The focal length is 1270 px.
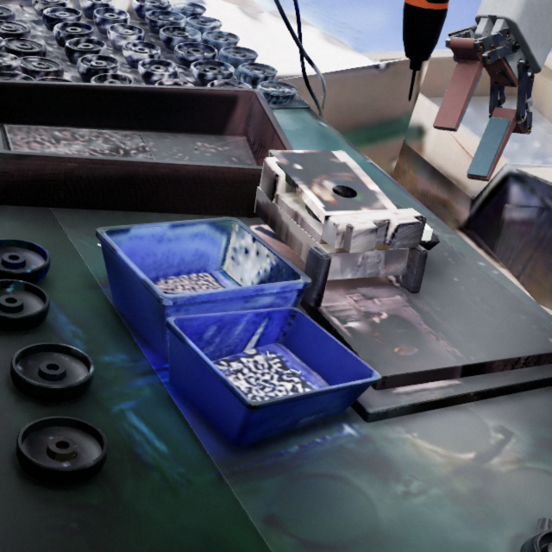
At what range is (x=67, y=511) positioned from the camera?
85.7cm

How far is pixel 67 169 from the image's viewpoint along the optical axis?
1241 mm

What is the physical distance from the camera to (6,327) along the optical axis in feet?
3.383

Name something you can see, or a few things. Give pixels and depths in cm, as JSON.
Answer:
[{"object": "blue bin", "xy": [336, 367], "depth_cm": 102.2}, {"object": "black round disc", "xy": [65, 366], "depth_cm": 98.1}]

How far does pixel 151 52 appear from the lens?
5.426 feet

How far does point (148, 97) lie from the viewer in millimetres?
1454

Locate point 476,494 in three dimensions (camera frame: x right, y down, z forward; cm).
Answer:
(15.1, 16.4, 95.2)

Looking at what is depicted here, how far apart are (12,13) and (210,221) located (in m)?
0.695

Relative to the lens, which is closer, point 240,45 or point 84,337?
point 84,337

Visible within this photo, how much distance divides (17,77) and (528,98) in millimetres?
652

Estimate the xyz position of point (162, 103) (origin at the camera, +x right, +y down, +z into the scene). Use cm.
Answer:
(-13.1, -20.0, 146.0)

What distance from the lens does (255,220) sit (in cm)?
128.7

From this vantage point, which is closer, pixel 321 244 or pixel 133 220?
pixel 321 244

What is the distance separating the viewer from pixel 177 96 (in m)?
1.463

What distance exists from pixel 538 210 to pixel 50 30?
34.43 inches

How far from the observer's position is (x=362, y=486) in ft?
3.073

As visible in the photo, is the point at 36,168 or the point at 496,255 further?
the point at 496,255

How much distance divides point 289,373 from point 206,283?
0.152 meters
